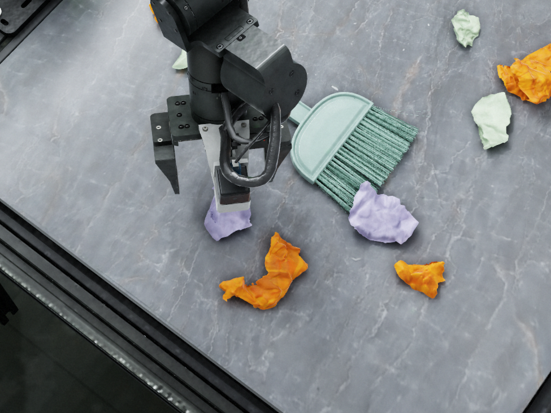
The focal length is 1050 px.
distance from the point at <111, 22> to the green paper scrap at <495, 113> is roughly 0.46 m
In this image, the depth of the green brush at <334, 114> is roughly 1.20 m.
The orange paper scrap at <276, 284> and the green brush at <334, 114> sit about 0.21 m from each other.
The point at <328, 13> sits 1.26 m from the camera.
